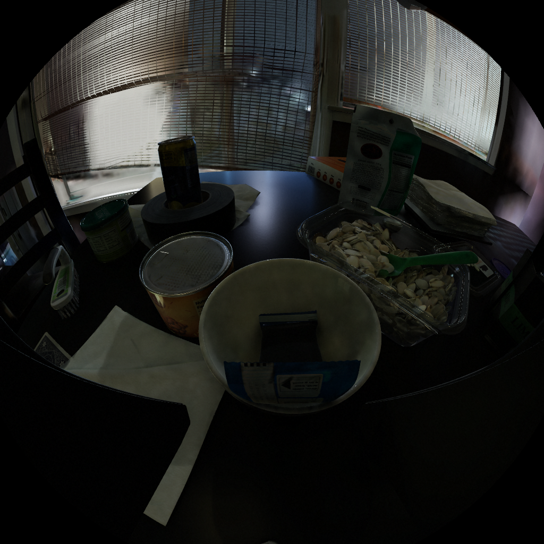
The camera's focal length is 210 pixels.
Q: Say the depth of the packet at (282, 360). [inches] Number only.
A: 5.0
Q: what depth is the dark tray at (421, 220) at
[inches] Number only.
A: 12.3
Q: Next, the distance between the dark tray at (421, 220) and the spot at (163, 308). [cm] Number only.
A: 41.2
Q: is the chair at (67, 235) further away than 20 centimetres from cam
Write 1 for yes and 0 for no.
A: 1
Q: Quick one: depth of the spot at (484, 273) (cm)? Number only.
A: 25.7
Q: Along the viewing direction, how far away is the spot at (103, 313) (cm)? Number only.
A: 19.2
